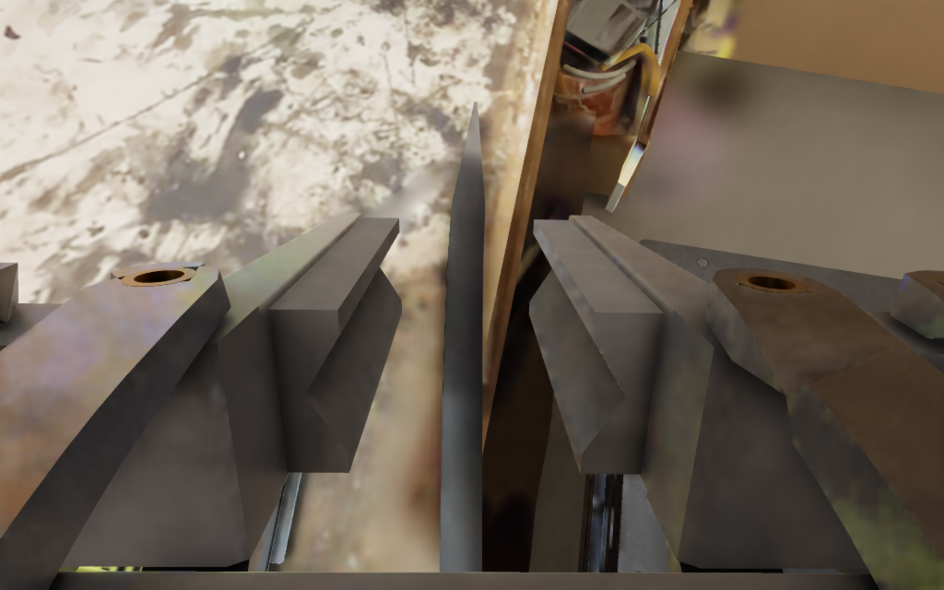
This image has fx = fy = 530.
The left/right displacement of point (x=502, y=292) relative to the tool tip is 3.1 cm right.
The left/right displacement of point (x=666, y=571) relative to the tool tip is 14.7 cm right.
The left/right displacement of point (x=527, y=159) relative to the tool tip is 5.8 cm right.
In the gripper's forward direction, the gap from the tips to point (x=527, y=159) measures 40.6 cm.
Along the tool axis, point (x=666, y=571) sits beyond the tool tip by 19.4 cm.
In the camera picture, the vertical way to aim at point (x=502, y=292) is down.
In the eye-in-hand camera, the up/down gap between the gripper's aim and point (x=666, y=571) is 28.7 cm down.
